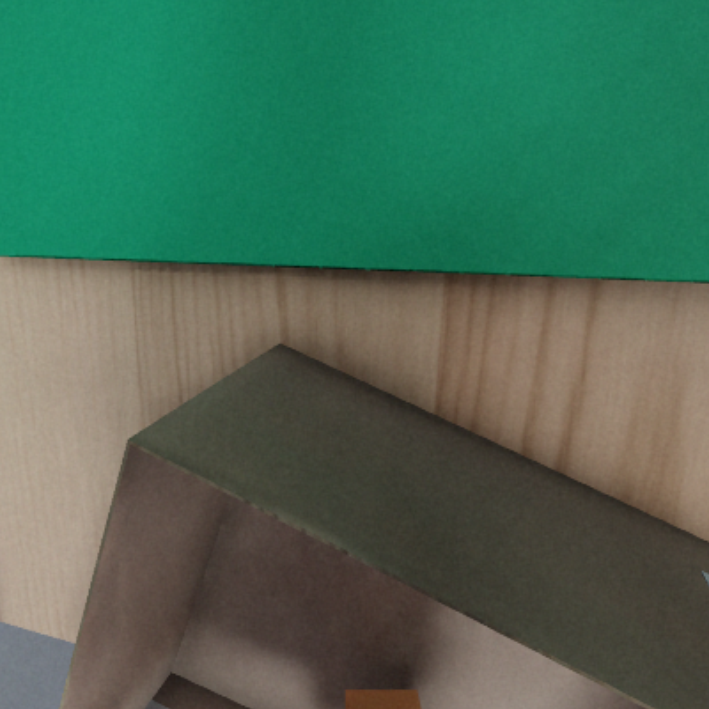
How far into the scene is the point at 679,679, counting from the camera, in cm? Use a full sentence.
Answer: From the viewpoint of this photo, the point at 679,679 is 7.7 centimetres away.
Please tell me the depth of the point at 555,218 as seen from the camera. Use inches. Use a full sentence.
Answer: The estimated depth of the point at 555,218 from the camera is 4.0 inches.
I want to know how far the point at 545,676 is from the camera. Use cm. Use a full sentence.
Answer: Looking through the camera, the point at 545,676 is about 13.5 centimetres away.
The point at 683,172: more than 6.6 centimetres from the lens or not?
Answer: yep
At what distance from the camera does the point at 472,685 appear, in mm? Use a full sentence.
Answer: From the lens, the point at 472,685 is about 141 millimetres away.
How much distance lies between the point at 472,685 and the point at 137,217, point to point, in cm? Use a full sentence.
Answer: The real-world distance between the point at 472,685 and the point at 137,217 is approximately 13.6 centimetres.
